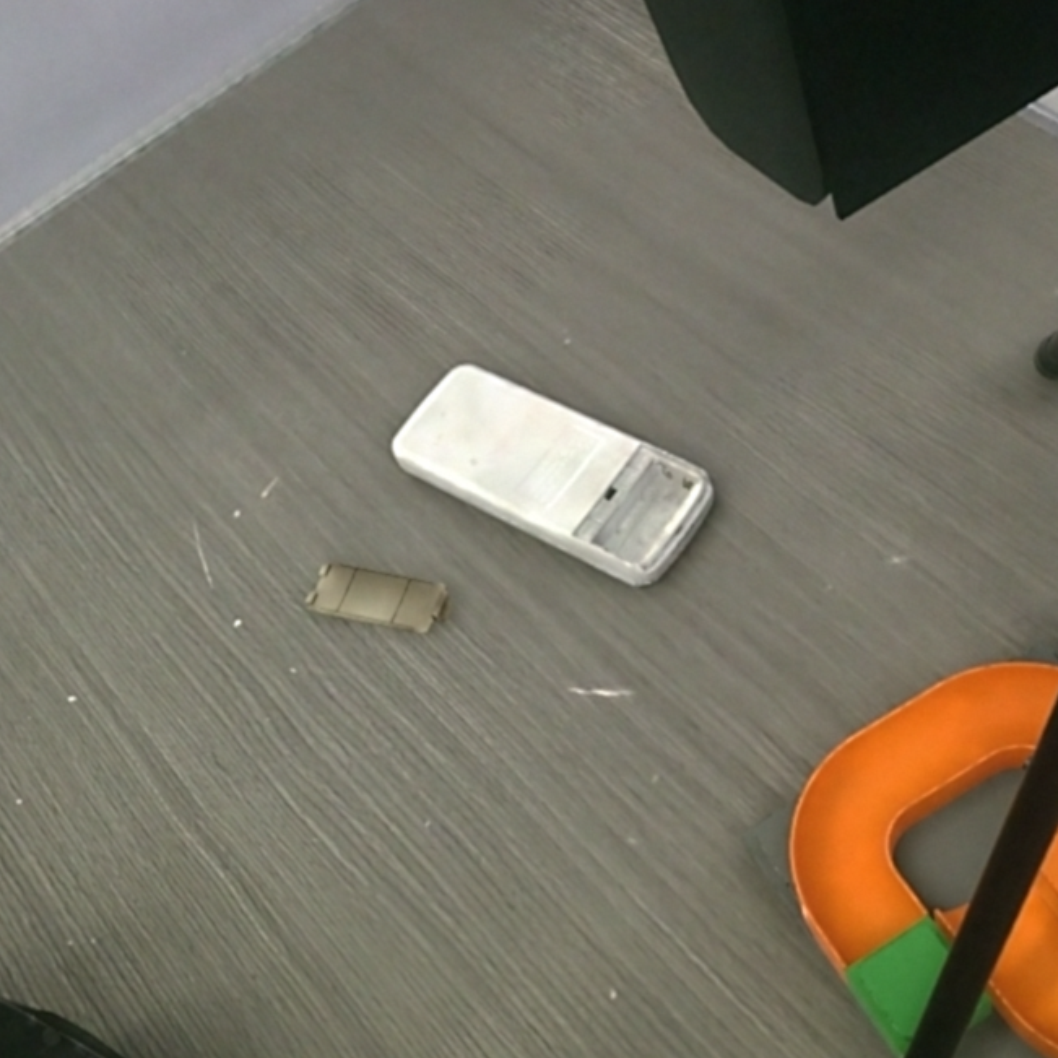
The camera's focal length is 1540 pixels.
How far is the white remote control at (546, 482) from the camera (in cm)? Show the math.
Real size: about 5.5 cm
Endpoints: (523, 530), (581, 414)
Size in pixels = sqrt((581 - 523)^2 + (530 - 414)^2) = 130 px
Depth = focal length * real size / size in pixels = 1540 * 5.5 / 130 = 65.2 cm
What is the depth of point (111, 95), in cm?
88.6
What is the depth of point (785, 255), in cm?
68.1
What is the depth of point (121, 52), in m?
0.875
